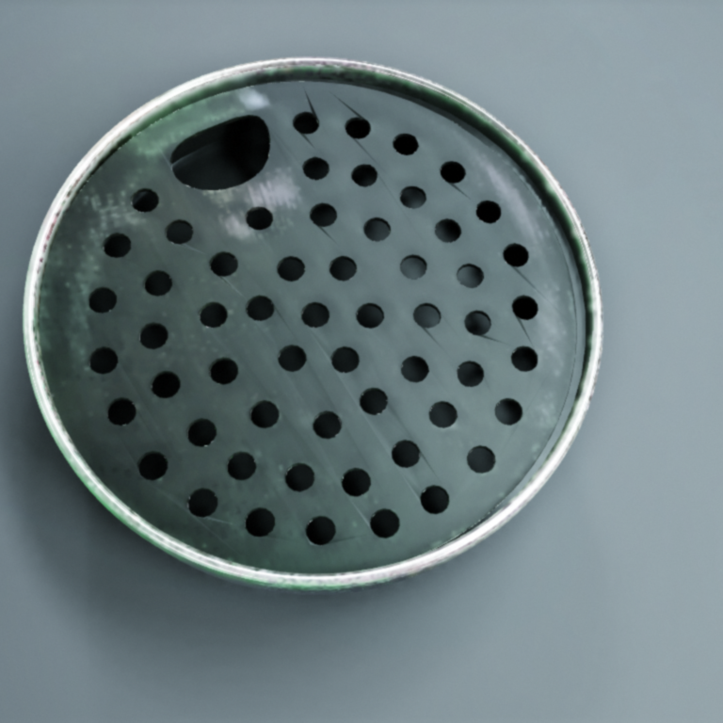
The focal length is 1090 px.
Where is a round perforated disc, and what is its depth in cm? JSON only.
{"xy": [554, 354], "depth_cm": 17.3}
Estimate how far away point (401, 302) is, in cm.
17.2
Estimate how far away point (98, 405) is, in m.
0.161
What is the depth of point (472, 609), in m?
0.192
